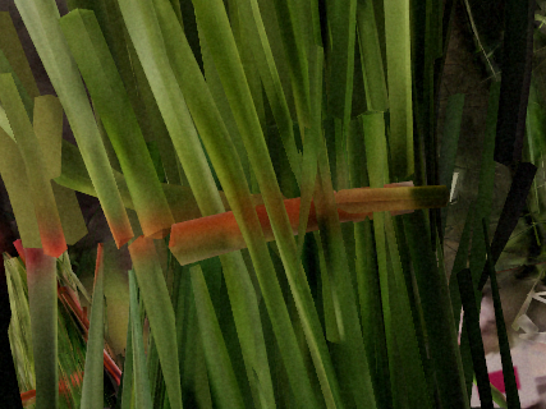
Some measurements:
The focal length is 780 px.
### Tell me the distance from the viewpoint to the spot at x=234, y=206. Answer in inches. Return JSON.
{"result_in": 5.1}

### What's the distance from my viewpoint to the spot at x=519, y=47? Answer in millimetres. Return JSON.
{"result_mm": 139}

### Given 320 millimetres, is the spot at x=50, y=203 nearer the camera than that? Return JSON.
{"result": true}

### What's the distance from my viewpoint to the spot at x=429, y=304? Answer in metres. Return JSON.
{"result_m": 0.146}

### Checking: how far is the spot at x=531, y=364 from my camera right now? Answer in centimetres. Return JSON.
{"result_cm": 57.1}

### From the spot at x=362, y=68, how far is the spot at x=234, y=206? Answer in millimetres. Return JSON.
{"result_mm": 36}

